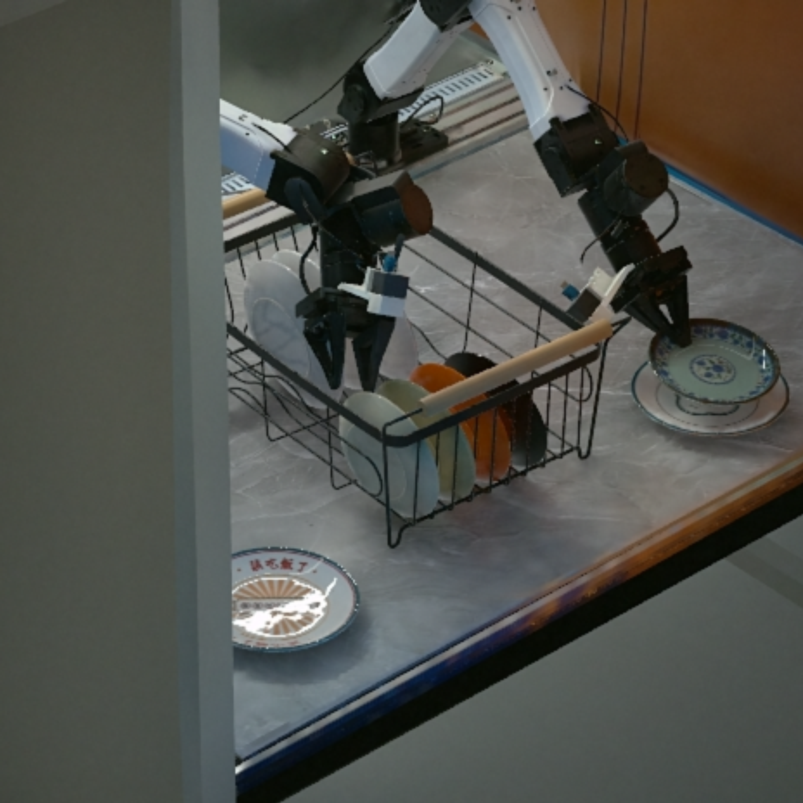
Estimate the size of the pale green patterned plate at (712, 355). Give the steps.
True span ≈ 15.0 cm
Opposite edges: (648, 362), (778, 362)
Apparent span = 778 - 648 = 130 px
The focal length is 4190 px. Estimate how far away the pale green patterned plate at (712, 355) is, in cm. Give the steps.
Depth = focal length · true span / apparent span = 4190 · 15.0 / 130 = 483.5 cm
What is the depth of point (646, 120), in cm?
525.6
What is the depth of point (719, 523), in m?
4.625
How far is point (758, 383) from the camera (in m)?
4.725
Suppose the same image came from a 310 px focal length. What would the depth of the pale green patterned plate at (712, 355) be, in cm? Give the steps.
Depth = focal length · true span / apparent span = 310 · 15.0 / 130 = 35.8 cm
